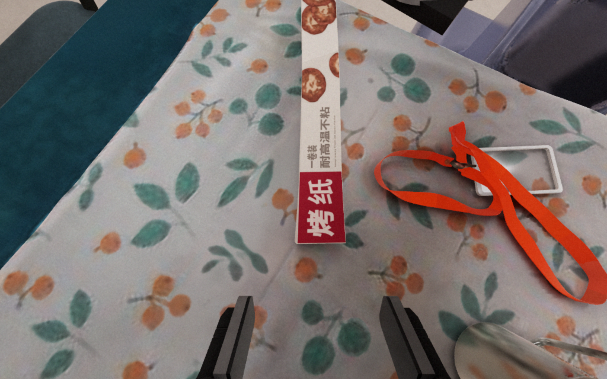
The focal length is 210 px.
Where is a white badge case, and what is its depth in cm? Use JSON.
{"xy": [529, 160], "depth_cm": 25.0}
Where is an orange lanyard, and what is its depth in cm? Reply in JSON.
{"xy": [488, 177], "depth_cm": 23.3}
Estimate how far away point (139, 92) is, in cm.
27.6
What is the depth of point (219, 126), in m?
0.265
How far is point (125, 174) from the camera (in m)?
0.254
